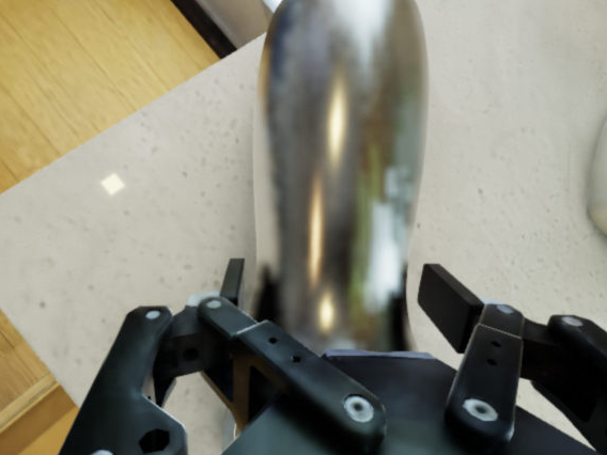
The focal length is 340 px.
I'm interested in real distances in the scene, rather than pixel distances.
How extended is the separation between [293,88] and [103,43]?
1298 millimetres

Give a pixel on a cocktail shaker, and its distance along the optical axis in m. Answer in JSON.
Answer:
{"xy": [363, 100], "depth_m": 0.132}

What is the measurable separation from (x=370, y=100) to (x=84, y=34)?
1355mm

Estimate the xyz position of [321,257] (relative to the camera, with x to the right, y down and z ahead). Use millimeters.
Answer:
(6, 11, 129)

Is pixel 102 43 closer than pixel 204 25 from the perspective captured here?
Yes

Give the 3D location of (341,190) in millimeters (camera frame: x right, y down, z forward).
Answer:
(14, -14, 129)

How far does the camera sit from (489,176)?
0.819 feet

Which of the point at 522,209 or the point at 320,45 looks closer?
the point at 320,45

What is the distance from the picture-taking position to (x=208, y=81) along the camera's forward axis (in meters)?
0.203

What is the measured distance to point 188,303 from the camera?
0.118 m

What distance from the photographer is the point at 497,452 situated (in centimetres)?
7.3

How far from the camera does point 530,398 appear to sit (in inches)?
8.90

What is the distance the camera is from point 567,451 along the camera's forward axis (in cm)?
7.7

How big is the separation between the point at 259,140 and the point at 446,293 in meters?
0.102

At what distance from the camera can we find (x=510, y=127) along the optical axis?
0.864 feet

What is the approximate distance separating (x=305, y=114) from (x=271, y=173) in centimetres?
2.7

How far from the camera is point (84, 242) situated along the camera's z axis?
16.8 cm

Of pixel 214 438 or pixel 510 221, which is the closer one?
pixel 214 438
